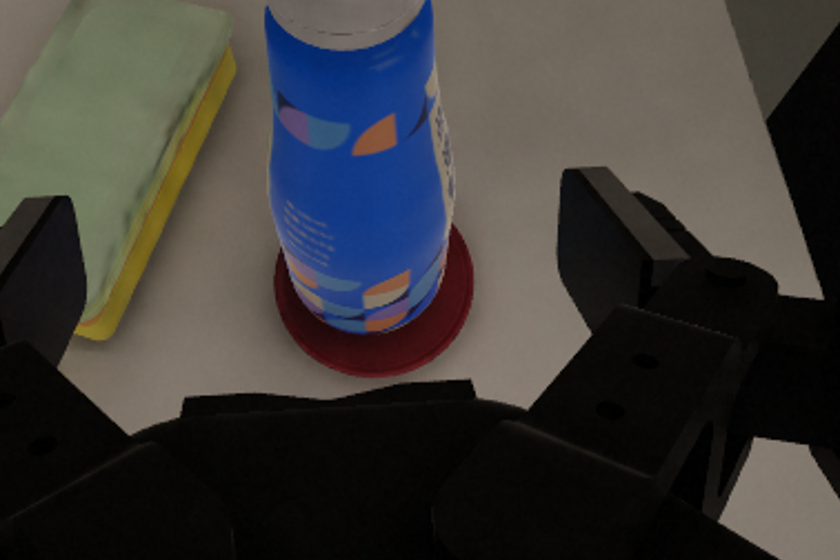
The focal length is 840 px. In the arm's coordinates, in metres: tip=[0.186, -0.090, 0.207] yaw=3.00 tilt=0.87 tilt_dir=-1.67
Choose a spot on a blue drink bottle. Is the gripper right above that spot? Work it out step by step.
Blue drink bottle: pixel (381, 185)
Going straight down, the gripper lands at: (361, 438)
Gap right in the image ≈ 0.013 m
Gap up in the image ≈ 0.047 m
Image right, in the arm's axes = (cos(yaw), sin(yaw)) = (cos(3.00), sin(3.00)) = (-0.990, 0.141)
Image up, in the arm's axes = (-sin(yaw), cos(yaw)) = (-0.141, -0.990)
Move = gap right × image right + gap up × image up = 0.013 × (-0.990, 0.141) + 0.047 × (-0.141, -0.990) = (-0.019, -0.045) m
Goal = tip + move = (0.186, -0.090) + (-0.019, -0.045) = (0.167, -0.135) m
Length of the move = √((-0.019)² + (-0.045)²) = 0.049 m
Lined up (within 0.02 m)? 0.049 ≥ 0.02, so no
